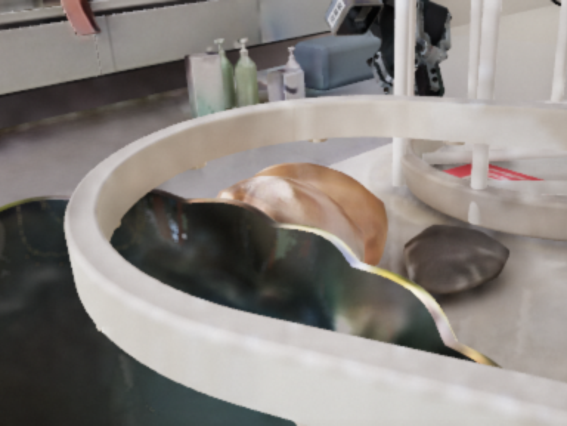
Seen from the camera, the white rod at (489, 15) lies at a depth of 35 cm.
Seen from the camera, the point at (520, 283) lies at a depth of 35 cm.
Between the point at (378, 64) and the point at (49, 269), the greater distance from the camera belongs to the point at (378, 64).
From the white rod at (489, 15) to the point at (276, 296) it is 21 cm.
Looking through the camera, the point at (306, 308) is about 25 cm away.
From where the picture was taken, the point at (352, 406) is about 15 cm away.
